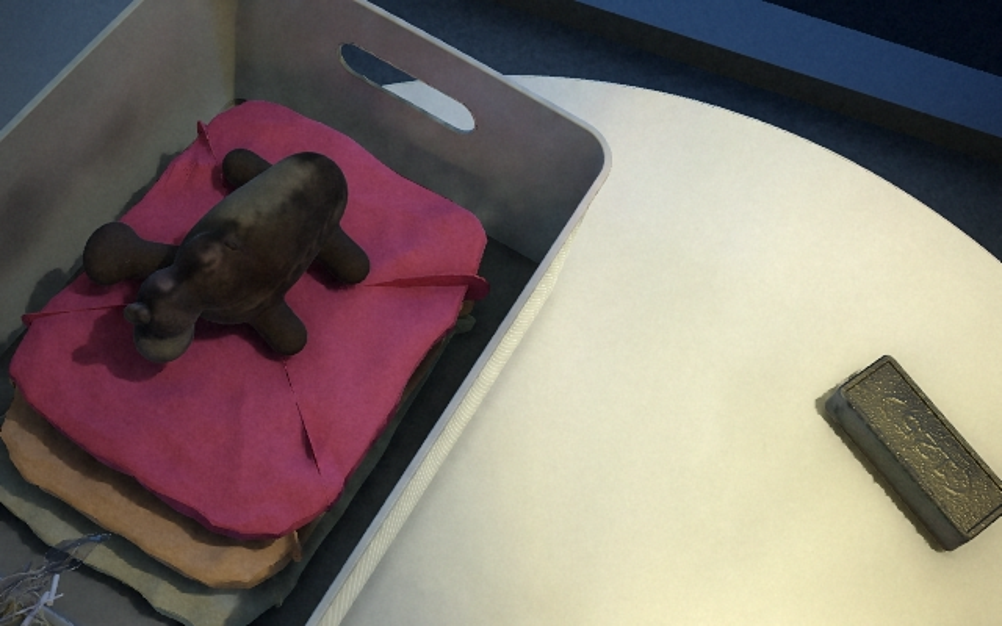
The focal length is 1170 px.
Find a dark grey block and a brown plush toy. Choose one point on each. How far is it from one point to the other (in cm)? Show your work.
Dark grey block: pixel (933, 460), depth ≈ 76.4 cm
Brown plush toy: pixel (266, 251), depth ≈ 63.8 cm
Gap in the image plane ≈ 43.0 cm
Depth gap = 76.4 - 63.8 = 12.6 cm
Distance = √(gap in the image plane² + depth gap²) = √(43.0² + 12.6²) = 44.8 cm
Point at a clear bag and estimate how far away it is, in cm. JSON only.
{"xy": [28, 612], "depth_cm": 46.3}
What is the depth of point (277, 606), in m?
0.679
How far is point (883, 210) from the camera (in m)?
0.883
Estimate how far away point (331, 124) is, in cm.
81.4
